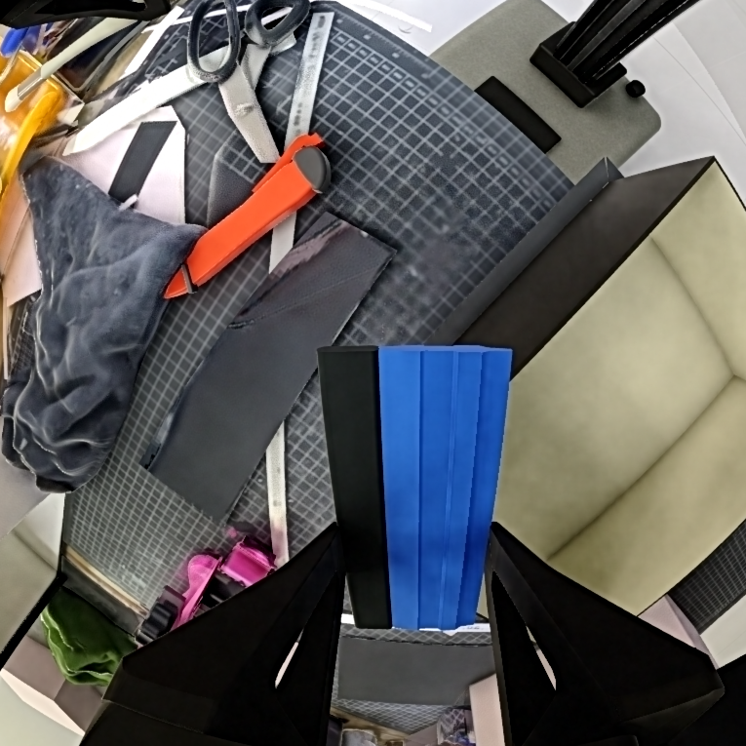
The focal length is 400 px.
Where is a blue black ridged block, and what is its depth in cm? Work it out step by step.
Position in the image: (425, 551)
Endpoints: (331, 488), (496, 488)
Size in pixels = 496 - 331 = 165 px
Physical size: about 4.2 cm
Distance from the camera = focal length * physical size / size in pixels = 400 * 4.2 / 165 = 10.2 cm
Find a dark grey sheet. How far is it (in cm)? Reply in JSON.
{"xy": [219, 466], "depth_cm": 28.1}
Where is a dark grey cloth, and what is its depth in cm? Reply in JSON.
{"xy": [54, 394], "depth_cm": 20.9}
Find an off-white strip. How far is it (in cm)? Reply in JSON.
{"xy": [149, 94], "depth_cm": 16.5}
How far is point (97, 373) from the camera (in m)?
0.218
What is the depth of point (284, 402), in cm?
26.1
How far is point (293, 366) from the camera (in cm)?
25.2
